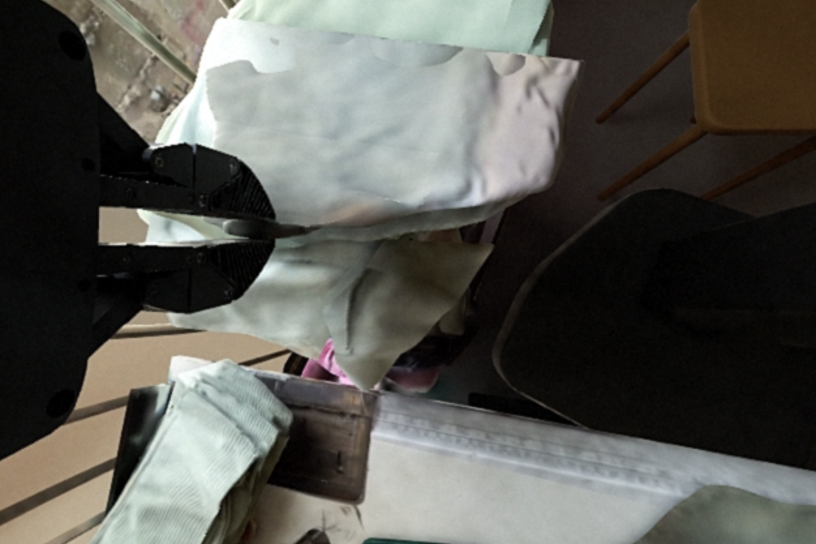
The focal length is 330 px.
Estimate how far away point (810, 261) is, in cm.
42.1
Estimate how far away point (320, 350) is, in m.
0.353
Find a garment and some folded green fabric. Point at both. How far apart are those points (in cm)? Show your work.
Garment: at (426, 287), depth ≈ 24.8 cm
Folded green fabric: at (129, 539), depth ≈ 29.4 cm
Gap in the image plane ≈ 34.2 cm
Depth gap = 29.4 − 24.8 = 4.6 cm
Straight-line distance = √(gap in the image plane² + depth gap²) = √(34.2² + 4.6²) = 34.5 cm
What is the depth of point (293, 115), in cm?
25.7
